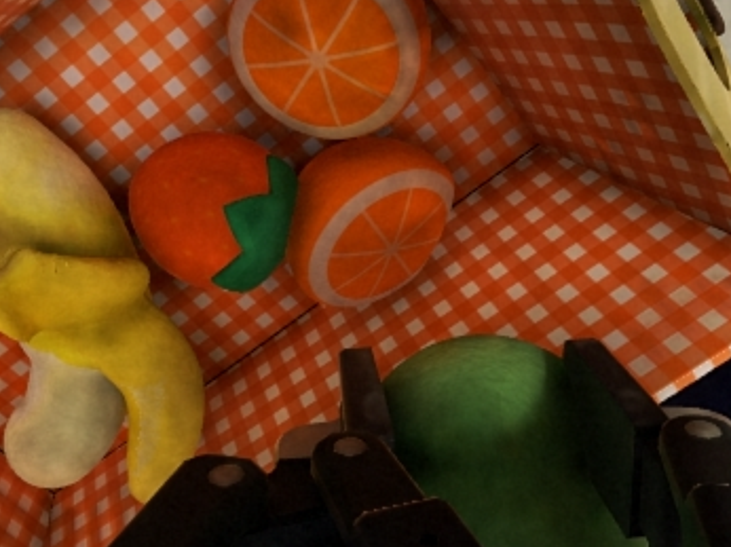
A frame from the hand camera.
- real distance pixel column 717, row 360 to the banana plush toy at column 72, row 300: 16.3 cm
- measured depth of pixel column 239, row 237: 22.5 cm
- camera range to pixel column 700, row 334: 21.8 cm
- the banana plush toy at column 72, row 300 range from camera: 21.7 cm
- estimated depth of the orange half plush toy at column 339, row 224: 23.4 cm
